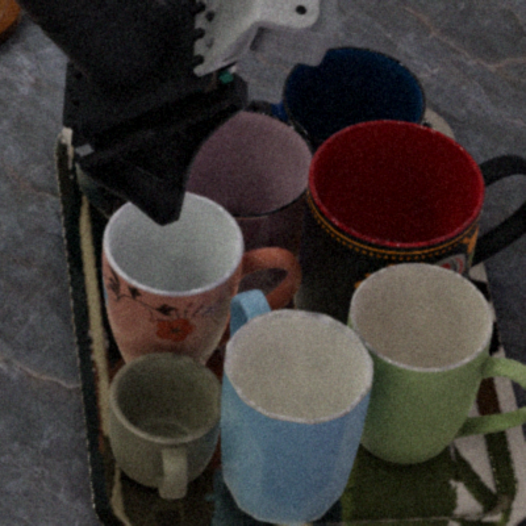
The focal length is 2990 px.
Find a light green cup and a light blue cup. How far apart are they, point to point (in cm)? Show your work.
Light green cup: pixel (439, 347), depth: about 176.9 cm
Light blue cup: pixel (286, 430), depth: about 164.2 cm
Difference across the image: about 10.7 cm
Depth difference = 176.9 - 164.2 = 12.7 cm
Straight-line distance = sqrt(difference across the image^2 + depth difference^2) = sqrt(10.7^2 + 12.7^2) = 16.6 cm
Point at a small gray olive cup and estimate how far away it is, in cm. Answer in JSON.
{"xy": [149, 446], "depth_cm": 170.2}
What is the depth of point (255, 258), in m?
1.749
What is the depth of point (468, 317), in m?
1.736
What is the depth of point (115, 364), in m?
1.803
